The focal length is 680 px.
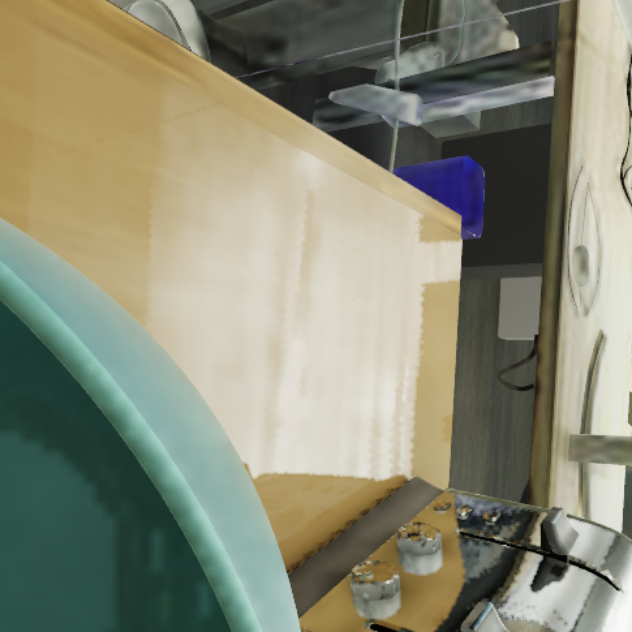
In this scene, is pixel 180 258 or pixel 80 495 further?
pixel 180 258

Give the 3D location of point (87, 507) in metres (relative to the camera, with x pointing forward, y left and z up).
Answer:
(0.135, 0.047, -0.039)

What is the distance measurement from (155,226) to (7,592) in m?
0.199

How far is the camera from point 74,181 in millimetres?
277

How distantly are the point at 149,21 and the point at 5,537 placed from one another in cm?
113.9

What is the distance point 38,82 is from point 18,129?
21mm

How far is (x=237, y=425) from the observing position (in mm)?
357

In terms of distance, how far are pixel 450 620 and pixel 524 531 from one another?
0.119 m

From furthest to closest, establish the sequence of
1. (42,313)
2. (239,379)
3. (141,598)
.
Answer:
(239,379) → (141,598) → (42,313)

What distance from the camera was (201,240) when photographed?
33.7 centimetres

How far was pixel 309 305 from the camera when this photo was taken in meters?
0.415

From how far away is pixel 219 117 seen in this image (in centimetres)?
35.1

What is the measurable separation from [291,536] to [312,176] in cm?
21.5

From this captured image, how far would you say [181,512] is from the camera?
6.1cm

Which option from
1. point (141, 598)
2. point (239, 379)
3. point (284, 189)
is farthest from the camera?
point (284, 189)

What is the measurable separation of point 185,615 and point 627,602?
0.341 metres

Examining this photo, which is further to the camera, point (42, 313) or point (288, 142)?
point (288, 142)

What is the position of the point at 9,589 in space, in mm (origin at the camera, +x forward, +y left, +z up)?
(140, 66, -59)

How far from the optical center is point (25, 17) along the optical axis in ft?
0.858

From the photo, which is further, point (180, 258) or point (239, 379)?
point (239, 379)

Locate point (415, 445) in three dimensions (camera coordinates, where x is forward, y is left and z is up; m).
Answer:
(0.537, -0.078, -0.103)

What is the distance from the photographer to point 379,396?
48.8cm

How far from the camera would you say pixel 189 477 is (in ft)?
0.209
